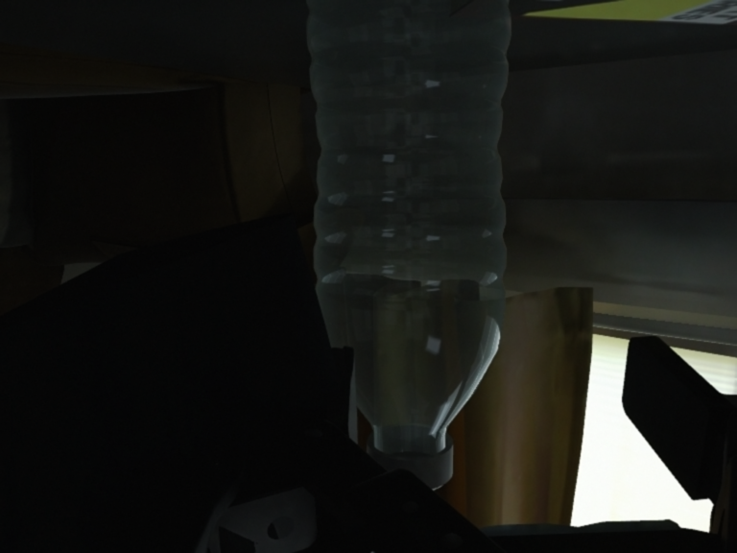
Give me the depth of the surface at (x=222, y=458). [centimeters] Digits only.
11

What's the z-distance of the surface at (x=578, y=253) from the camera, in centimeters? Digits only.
97

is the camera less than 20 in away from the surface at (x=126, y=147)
No.

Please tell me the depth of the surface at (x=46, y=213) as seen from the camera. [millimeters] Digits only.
1090

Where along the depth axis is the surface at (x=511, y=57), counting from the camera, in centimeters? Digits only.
55

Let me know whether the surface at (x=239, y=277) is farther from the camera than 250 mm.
No.

